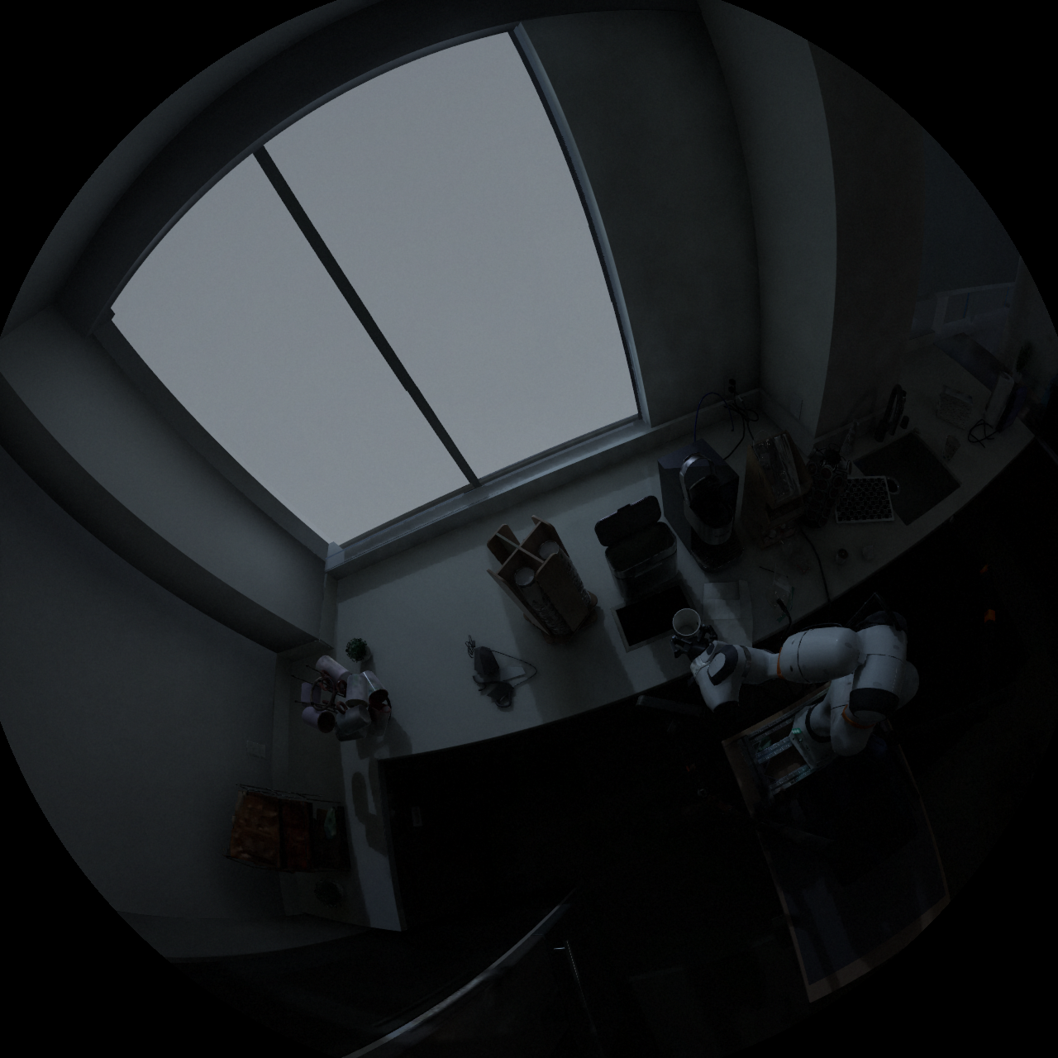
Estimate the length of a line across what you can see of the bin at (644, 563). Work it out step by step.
True size ≈ 24.5 cm
Opposite edges: (607, 562), (671, 530)
Size in the image = √((671 − 607)² + (562 − 530)²) = 72 px
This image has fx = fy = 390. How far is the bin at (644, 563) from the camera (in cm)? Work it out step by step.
Distance = focal length × true size ÷ size in the image = 390 × 24.5 ÷ 72 = 132.7 cm
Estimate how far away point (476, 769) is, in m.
1.986
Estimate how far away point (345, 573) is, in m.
1.992
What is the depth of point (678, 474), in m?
1.233
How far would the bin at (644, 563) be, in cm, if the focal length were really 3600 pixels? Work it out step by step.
Distance = focal length × true size ÷ size in the image = 3600 × 24.5 ÷ 72 = 1225.0 cm
